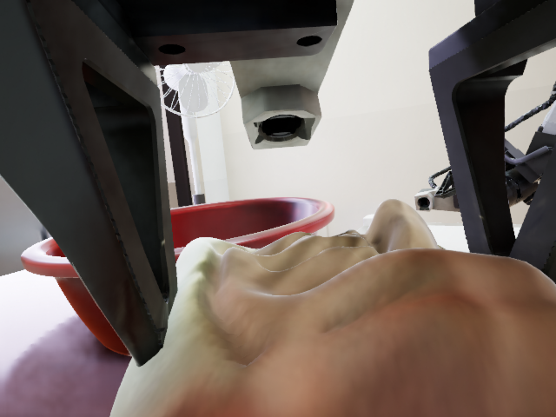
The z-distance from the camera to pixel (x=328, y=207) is 0.395 m.
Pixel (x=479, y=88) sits 0.090 m from the camera.
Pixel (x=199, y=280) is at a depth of 0.078 m.
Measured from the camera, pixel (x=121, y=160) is 0.080 m away.
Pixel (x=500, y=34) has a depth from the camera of 0.071 m.
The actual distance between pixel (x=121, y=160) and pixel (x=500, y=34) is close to 0.093 m.
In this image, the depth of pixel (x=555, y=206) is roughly 0.061 m.
